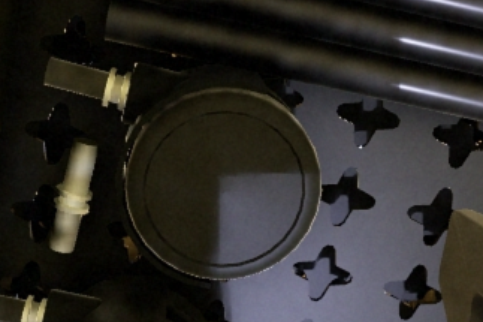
Measured at the fingertips, my distance to the pin is 81 mm.
Measured from the fingertips, pixel (60, 274) is 95 mm away.
Counting only the direction the gripper points, pixel (337, 59) is ahead of the jaw tips by 71 mm.
Taken left-right from the claw, pixel (337, 59) is located 31 mm to the right.
